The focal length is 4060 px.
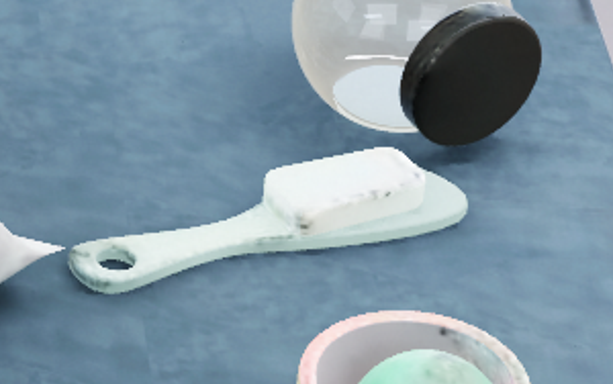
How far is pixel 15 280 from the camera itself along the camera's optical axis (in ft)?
5.317

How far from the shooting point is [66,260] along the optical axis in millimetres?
1635

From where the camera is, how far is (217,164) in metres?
1.699

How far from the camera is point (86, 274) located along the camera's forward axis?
161.8 cm

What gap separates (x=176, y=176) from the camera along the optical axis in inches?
66.49

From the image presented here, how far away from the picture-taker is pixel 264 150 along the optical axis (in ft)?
5.611

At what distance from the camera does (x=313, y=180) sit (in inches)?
65.33

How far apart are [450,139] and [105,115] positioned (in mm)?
147

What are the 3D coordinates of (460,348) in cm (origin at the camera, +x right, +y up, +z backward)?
(5.8, -5.9, -154.1)

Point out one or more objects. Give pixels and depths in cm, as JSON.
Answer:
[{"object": "light green brush", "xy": [319, 217], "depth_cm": 164.7}, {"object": "clear jar", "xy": [352, 70], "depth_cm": 169.4}]

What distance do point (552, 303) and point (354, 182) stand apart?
9.5cm

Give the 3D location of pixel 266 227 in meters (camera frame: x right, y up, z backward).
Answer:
(-0.016, -0.015, -1.654)

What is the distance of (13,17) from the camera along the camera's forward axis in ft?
5.819

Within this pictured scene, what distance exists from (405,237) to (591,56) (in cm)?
16.8

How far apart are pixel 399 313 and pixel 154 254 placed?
133 millimetres
